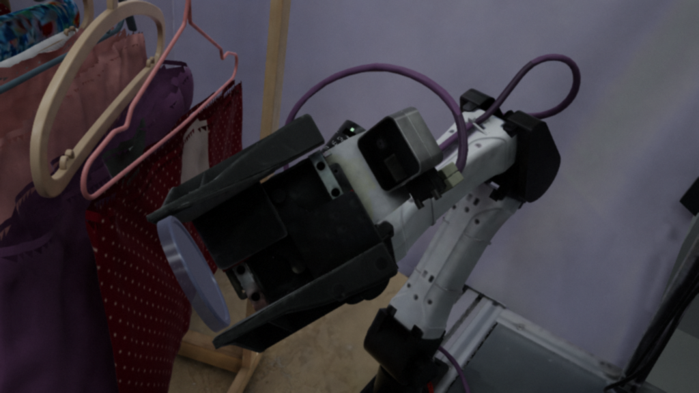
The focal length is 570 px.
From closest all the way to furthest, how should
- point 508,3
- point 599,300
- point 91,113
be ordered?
1. point 91,113
2. point 508,3
3. point 599,300

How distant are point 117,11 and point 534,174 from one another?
46.1 centimetres

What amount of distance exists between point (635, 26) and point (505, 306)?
49.2 cm

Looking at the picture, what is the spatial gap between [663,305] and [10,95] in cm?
86.2

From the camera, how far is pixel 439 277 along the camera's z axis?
65.9 cm

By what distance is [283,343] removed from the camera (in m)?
0.85

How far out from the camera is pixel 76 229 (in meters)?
0.50

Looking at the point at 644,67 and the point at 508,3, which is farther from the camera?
the point at 508,3

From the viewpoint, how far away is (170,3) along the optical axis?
1.18 metres

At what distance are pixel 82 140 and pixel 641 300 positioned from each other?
0.78 m

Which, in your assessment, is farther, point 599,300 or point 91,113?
point 599,300

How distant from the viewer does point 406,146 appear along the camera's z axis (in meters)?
0.35

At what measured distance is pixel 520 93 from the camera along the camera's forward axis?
833 millimetres

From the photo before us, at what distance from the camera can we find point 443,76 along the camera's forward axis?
89.4 cm

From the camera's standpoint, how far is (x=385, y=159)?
0.37 metres

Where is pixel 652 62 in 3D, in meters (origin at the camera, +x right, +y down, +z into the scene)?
(0.383, -0.169, 0.720)

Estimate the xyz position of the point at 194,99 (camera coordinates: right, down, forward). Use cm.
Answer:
(-34.4, -21.4, 126.2)
